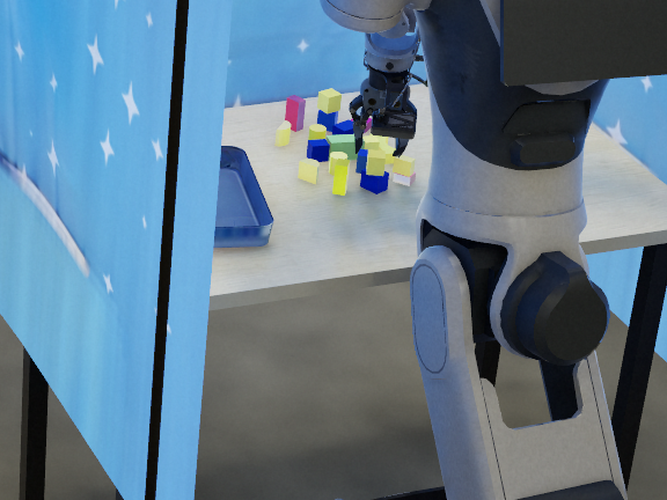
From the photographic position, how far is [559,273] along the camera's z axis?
302.7cm

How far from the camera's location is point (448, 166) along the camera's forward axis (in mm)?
3087

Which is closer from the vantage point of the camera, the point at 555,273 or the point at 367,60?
the point at 555,273

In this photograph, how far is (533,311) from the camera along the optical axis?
9.913 feet

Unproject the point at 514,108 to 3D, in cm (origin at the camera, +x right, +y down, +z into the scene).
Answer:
(24.6, -19.3, 299.5)

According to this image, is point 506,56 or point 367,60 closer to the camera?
point 506,56

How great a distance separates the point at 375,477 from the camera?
4142 mm

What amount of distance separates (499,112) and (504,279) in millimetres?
237

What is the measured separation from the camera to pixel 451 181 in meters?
3.09

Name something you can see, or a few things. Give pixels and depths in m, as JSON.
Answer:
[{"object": "yellow rectangular block", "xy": [342, 183], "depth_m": 3.516}]

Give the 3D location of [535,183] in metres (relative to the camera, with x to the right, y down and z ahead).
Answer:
(0.281, -0.093, 3.067)

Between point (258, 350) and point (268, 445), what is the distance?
341 mm

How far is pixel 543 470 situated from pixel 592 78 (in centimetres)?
58.4

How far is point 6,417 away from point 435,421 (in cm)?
127.1

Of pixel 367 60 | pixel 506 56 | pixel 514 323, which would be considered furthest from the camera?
pixel 367 60

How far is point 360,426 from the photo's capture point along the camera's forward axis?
4288 mm

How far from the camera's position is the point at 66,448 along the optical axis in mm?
4129

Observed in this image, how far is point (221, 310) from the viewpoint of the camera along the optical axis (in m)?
4.62
